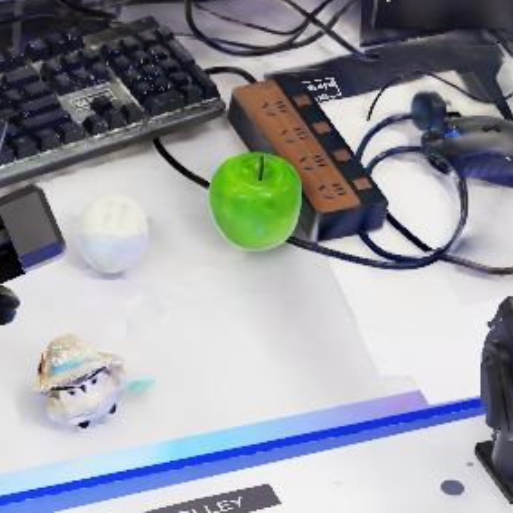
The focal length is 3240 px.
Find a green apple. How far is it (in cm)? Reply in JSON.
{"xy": [239, 192], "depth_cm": 277.4}
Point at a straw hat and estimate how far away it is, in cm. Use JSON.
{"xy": [100, 382], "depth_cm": 259.9}
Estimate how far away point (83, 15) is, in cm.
306.2
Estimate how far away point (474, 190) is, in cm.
290.1
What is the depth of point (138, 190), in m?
2.868
